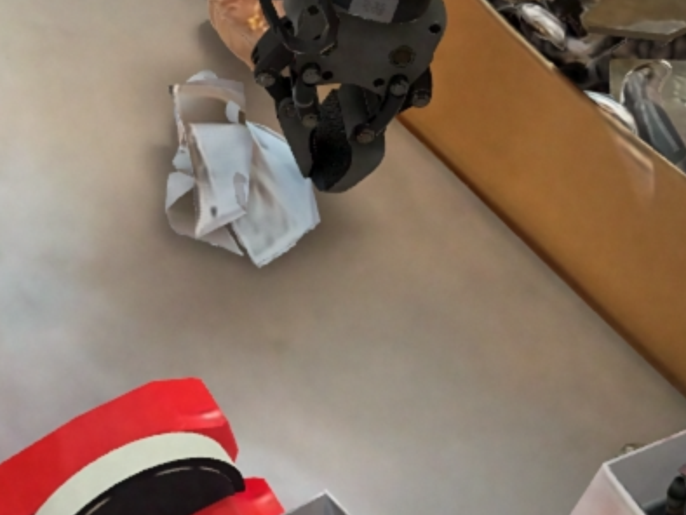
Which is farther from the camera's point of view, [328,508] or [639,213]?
[639,213]

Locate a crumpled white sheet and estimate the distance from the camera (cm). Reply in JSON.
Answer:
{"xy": [237, 188], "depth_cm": 86.1}

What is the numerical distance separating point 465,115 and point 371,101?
3.70 inches

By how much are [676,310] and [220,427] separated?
0.274m

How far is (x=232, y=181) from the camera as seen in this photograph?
0.863 metres

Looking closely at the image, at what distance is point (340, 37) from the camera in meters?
0.812

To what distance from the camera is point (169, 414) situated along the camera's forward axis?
2.214 ft

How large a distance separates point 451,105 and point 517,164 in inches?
2.17

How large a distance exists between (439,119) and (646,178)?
151 mm

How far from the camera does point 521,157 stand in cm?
90.0

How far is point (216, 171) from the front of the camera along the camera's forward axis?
0.862 meters

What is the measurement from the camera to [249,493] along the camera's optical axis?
0.659m

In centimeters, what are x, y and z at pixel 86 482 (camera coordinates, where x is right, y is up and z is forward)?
(-9.0, -7.9, 60.9)

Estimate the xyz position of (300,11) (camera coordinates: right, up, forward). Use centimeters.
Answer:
(-2.0, 11.5, 80.1)

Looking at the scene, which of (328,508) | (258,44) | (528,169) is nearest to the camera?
(328,508)

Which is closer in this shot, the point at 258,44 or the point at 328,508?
the point at 328,508

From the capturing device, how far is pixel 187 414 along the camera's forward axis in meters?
0.677

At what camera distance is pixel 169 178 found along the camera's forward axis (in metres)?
0.873
